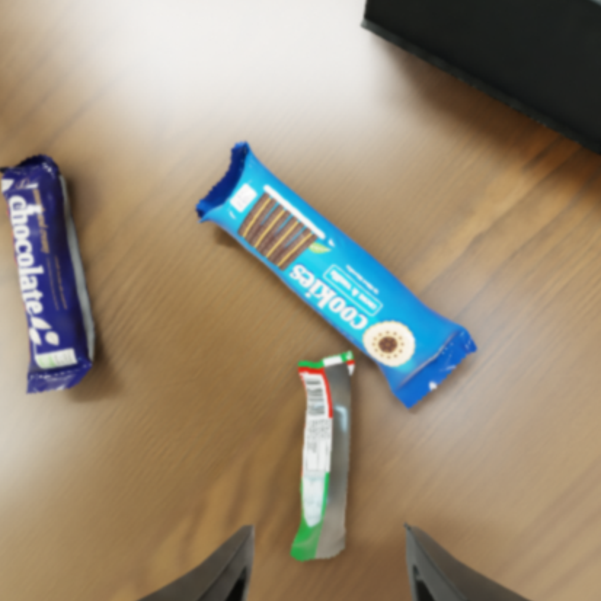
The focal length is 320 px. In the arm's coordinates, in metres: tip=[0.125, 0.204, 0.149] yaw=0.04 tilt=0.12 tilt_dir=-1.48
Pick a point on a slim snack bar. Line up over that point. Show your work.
Slim snack bar: pixel (322, 383)
Spot straight below the gripper: (331, 437)
Gap right in the picture ≈ -0.006 m
Gap up in the picture ≈ 0.033 m
Picture right, in the arm's axes = (cos(yaw), sin(yaw)) = (cos(0.04), sin(0.04)) = (0.999, 0.040)
Picture up, in the arm's axes = (-sin(yaw), cos(yaw)) = (-0.040, 0.999)
Move = gap right · picture right + gap up · picture up = -0.006 · (0.999, 0.040) + 0.033 · (-0.040, 0.999) = (-0.007, 0.033) m
Target = tip + move = (0.125, 0.204) + (-0.007, 0.033) = (0.118, 0.237) m
Length of the move = √((-0.007)² + 0.033²) = 0.034 m
Lined up to begin with (within 0.02 m)? 0.034 ≥ 0.02, so no
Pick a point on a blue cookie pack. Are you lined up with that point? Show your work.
Blue cookie pack: pixel (315, 258)
Spot straight below the gripper: (331, 437)
Gap right in the picture ≈ -0.010 m
Gap up in the picture ≈ 0.110 m
Picture right, in the arm's axes = (cos(yaw), sin(yaw)) = (cos(0.04), sin(0.04)) = (0.999, 0.040)
Picture up, in the arm's axes = (-sin(yaw), cos(yaw)) = (-0.040, 0.999)
Move = gap right · picture right + gap up · picture up = -0.010 · (0.999, 0.040) + 0.110 · (-0.040, 0.999) = (-0.014, 0.109) m
Target = tip + move = (0.125, 0.204) + (-0.014, 0.109) = (0.111, 0.313) m
Length of the move = √((-0.014)² + 0.109²) = 0.110 m
Lined up (within 0.02 m)? 0.110 ≥ 0.02, so no
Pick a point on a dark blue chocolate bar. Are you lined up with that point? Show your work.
Dark blue chocolate bar: pixel (47, 299)
Spot straight below the gripper: (331, 437)
Gap right in the picture ≈ -0.174 m
Gap up in the picture ≈ 0.085 m
Picture right, in the arm's axes = (cos(yaw), sin(yaw)) = (cos(0.04), sin(0.04)) = (0.999, 0.040)
Picture up, in the arm's axes = (-sin(yaw), cos(yaw)) = (-0.040, 0.999)
Move = gap right · picture right + gap up · picture up = -0.174 · (0.999, 0.040) + 0.085 · (-0.040, 0.999) = (-0.177, 0.078) m
Target = tip + move = (0.125, 0.204) + (-0.177, 0.078) = (-0.052, 0.282) m
Length of the move = √((-0.177)² + 0.078²) = 0.193 m
Lined up (within 0.02 m)? 0.193 ≥ 0.02, so no
